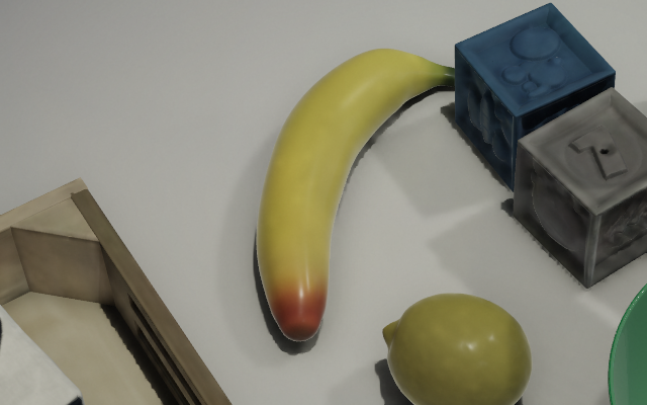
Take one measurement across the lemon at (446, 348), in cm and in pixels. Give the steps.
Real size ~ 5.9 cm
Edge pixels: (388, 348), (530, 348)
Size in the image = 530 - 388 = 142 px
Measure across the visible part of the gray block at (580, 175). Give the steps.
Real size ~ 8.0 cm
Edge pixels: (580, 104), (580, 283)
Size in the image = 283 - 104 = 179 px
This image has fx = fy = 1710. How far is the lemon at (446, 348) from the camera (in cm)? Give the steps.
Distance from the camera = focal length * real size / size in the image = 1710 * 5.9 / 142 = 71.0 cm
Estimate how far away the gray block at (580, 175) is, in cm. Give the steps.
Distance from the camera = focal length * real size / size in the image = 1710 * 8.0 / 179 = 76.4 cm
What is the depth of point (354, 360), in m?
0.752
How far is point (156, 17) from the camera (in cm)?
89.7
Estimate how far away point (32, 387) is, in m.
0.657
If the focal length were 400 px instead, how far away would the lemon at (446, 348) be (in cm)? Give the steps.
Distance from the camera = focal length * real size / size in the image = 400 * 5.9 / 142 = 16.6 cm
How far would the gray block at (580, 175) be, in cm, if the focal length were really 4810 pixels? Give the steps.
Distance from the camera = focal length * real size / size in the image = 4810 * 8.0 / 179 = 215.0 cm
